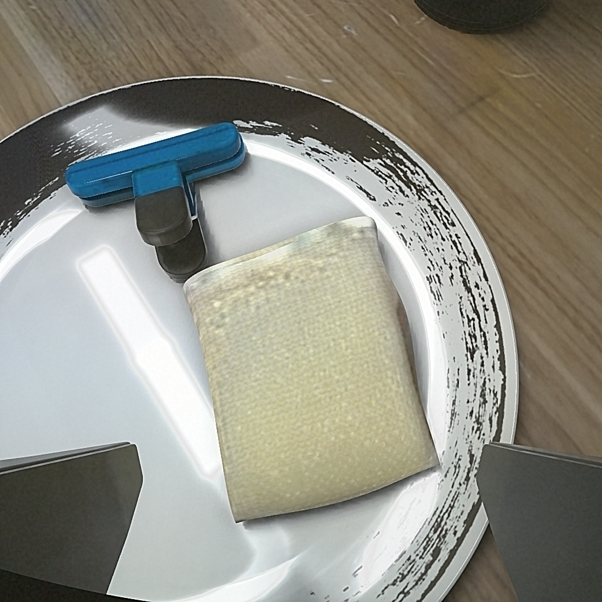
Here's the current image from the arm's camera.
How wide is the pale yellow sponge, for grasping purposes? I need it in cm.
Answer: 7.6 centimetres
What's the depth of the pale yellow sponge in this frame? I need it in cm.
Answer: 21.4 centimetres
